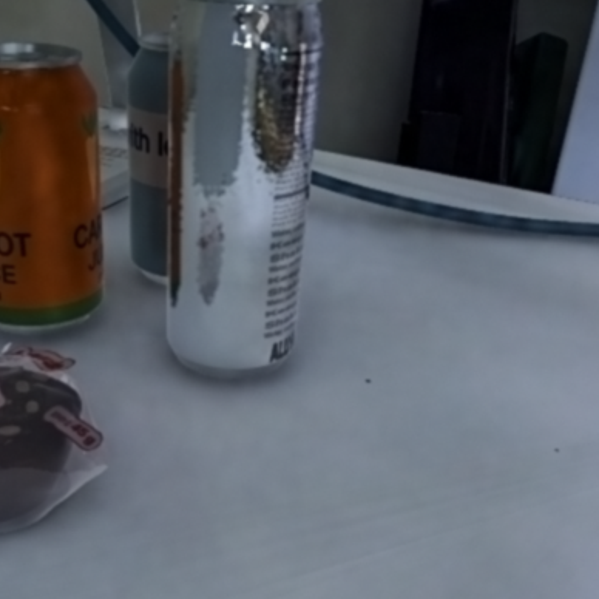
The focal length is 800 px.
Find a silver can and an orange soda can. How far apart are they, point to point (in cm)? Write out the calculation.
Silver can: at (230, 173), depth ≈ 30.1 cm
Orange soda can: at (50, 119), depth ≈ 32.7 cm
Difference in the image plane ≈ 7.9 cm
Depth difference = 32.7 - 30.1 = 2.6 cm
Distance = sqrt(difference in the image plane^2 + depth difference^2) = sqrt(7.9^2 + 2.6^2) = 8.3 cm
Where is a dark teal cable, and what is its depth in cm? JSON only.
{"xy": [454, 212], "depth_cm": 52.9}
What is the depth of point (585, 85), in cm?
108.4
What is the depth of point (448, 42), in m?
1.662
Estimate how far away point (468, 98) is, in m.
1.688
